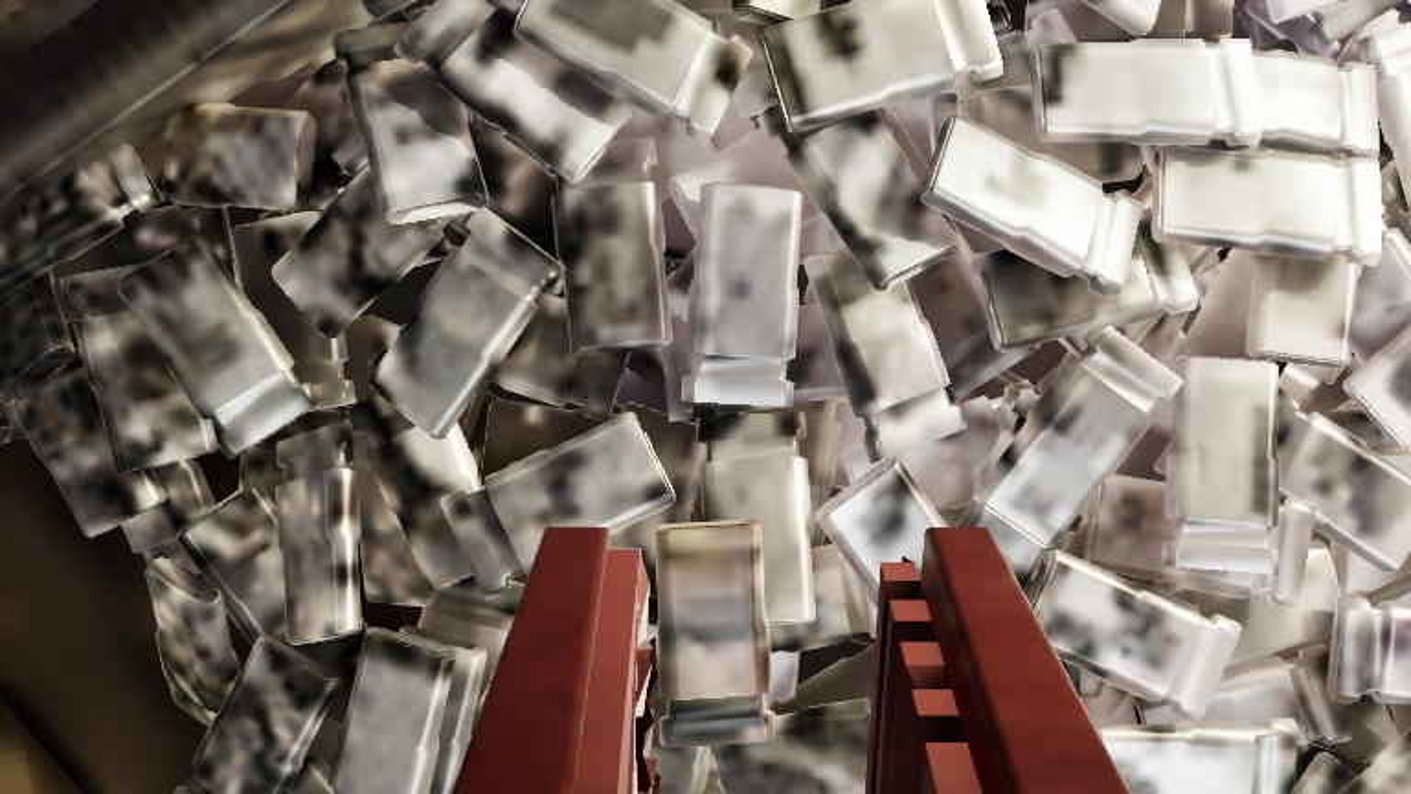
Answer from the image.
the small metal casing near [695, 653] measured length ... 1.7cm.
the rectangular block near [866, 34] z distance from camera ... 9.2cm.
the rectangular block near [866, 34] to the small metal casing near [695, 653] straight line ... 4.9cm.
